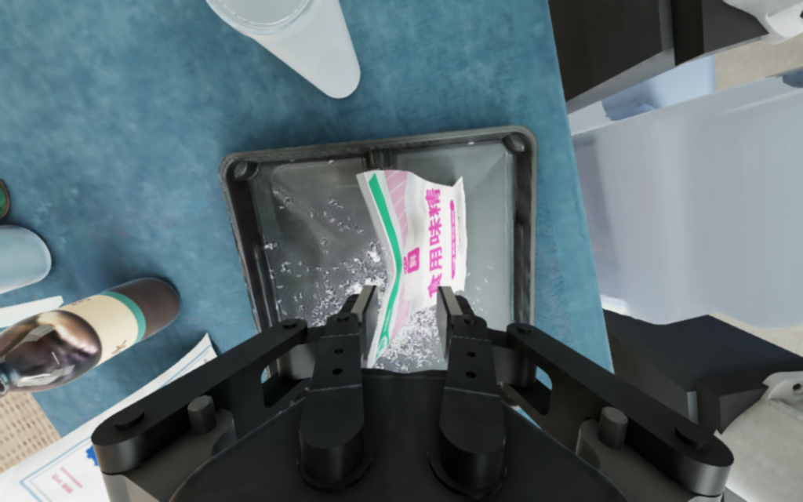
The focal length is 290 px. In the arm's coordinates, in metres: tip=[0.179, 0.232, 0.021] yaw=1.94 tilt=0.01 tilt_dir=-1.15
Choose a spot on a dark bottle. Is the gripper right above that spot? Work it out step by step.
Dark bottle: pixel (78, 343)
Spot straight below the gripper: (408, 282)
Offset right in the picture ≈ -0.257 m
Offset up in the picture ≈ -0.060 m
Picture right, in the arm's axes = (cos(yaw), sin(yaw)) = (cos(1.94), sin(1.94)) = (-0.361, 0.933)
Picture up, in the arm's axes = (-sin(yaw), cos(yaw)) = (-0.933, -0.361)
Move = offset right × picture right + offset up × picture up = -0.257 × (-0.361, 0.933) + (-0.060) × (-0.933, -0.361) = (0.149, -0.218) m
Target = tip + move = (0.179, 0.232) + (0.149, -0.218) = (0.328, 0.014) m
Length of the move = √(0.149² + (-0.218)²) = 0.264 m
Lined up (within 0.02 m)? 0.264 ≥ 0.02, so no
